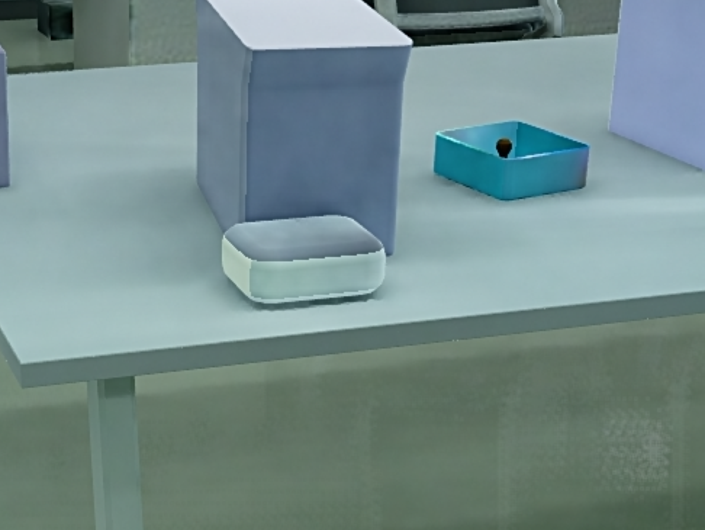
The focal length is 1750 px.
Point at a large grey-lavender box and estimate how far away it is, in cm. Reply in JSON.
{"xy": [308, 127], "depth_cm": 179.2}
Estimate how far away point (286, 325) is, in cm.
167.3
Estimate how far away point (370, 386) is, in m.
3.43
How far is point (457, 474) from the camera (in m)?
3.06
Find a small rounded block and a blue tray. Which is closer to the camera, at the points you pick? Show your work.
Small rounded block: at (335, 246), depth: about 172.1 cm
Blue tray: at (543, 164), depth: about 204.9 cm
Compare the depths: 172.1 < 204.9
Closer: small rounded block
